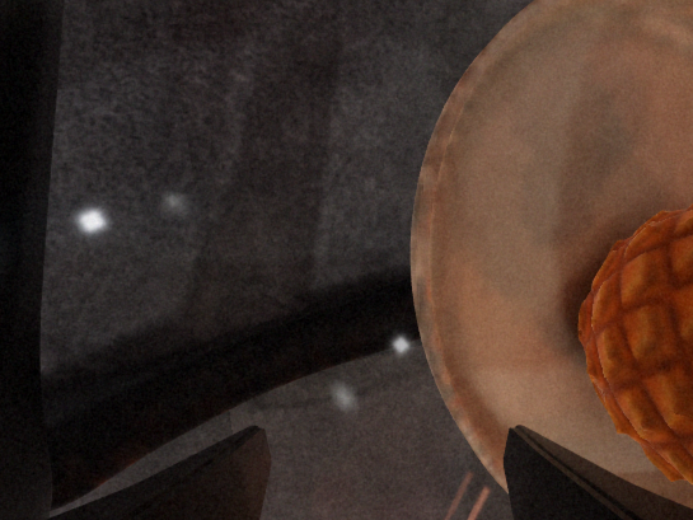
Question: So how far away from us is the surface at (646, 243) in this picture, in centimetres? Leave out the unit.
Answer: 14.3

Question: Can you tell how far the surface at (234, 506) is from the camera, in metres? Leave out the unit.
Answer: 0.084

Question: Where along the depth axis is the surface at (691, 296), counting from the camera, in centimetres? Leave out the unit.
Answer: 12.0

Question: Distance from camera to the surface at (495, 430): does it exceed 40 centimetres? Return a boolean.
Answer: false

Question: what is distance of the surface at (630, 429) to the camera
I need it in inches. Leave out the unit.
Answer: 5.8

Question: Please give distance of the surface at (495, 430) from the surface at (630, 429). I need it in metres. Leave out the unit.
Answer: 0.042

